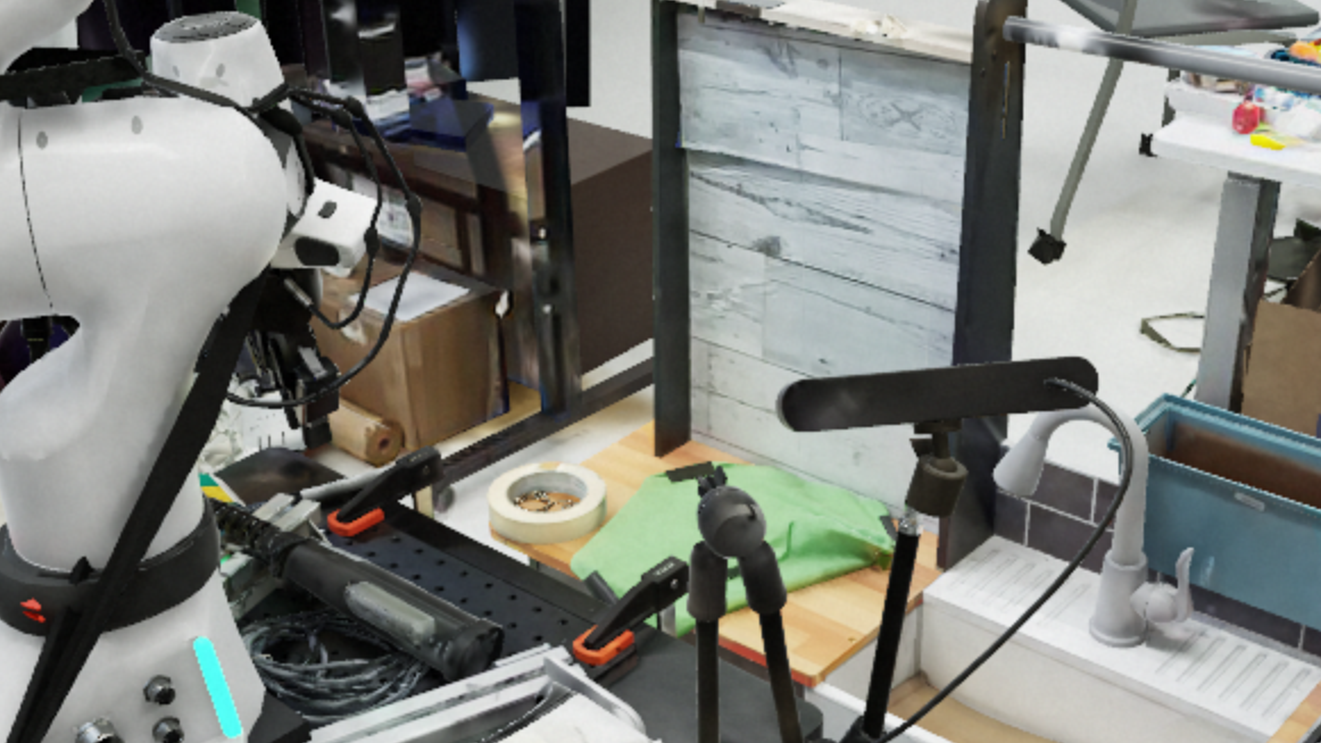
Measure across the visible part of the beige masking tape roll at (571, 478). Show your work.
Actual size ≈ 11.2 cm
Opposite edges: (489, 503), (607, 503)
Apparent size = 607 - 489 = 118 px
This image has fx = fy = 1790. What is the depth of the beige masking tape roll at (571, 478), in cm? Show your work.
Depth = focal length × actual size / apparent size = 1790 × 11.2 / 118 = 169.9 cm
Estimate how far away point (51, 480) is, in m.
0.977
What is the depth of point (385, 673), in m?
1.236
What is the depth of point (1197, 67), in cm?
130.9
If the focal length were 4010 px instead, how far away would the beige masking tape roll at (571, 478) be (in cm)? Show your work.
Depth = focal length × actual size / apparent size = 4010 × 11.2 / 118 = 380.6 cm
